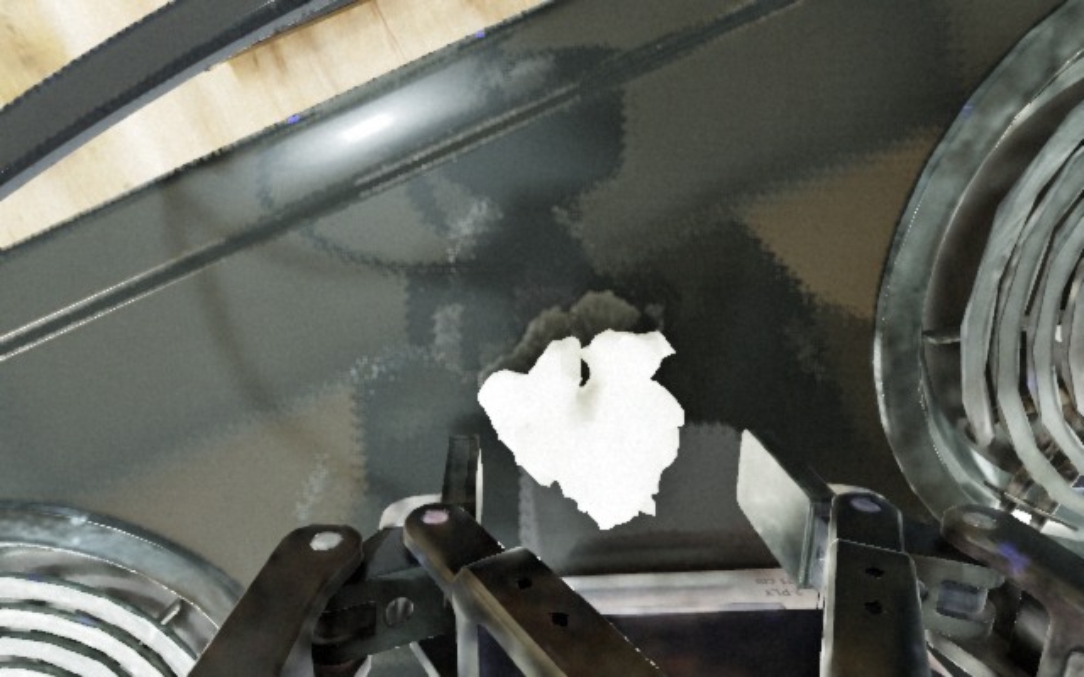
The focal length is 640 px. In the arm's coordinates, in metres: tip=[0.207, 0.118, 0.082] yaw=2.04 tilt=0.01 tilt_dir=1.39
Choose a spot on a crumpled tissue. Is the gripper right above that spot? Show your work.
Crumpled tissue: at (530, 412)
Going straight down, the gripper lands at: (596, 433)
Gap right in the image: about -0.018 m
Gap up in the image: about 0.005 m
Image right, in the arm's axes = (cos(yaw), sin(yaw)) = (cos(2.04), sin(2.04)) = (-0.452, 0.892)
Image up, in the arm's axes = (-sin(yaw), cos(yaw)) = (-0.892, -0.452)
Move = gap right * image right + gap up * image up = -0.018 * (-0.452, 0.892) + 0.005 * (-0.892, -0.452) = (0.004, -0.018) m
New position = tip + move = (0.207, 0.118) + (0.004, -0.018) = (0.211, 0.100) m
Length of the move = sqrt(0.004^2 + (-0.018)^2) = 0.018 m
Lined up (within 0.02 m)? 0.018 < 0.02, so yes
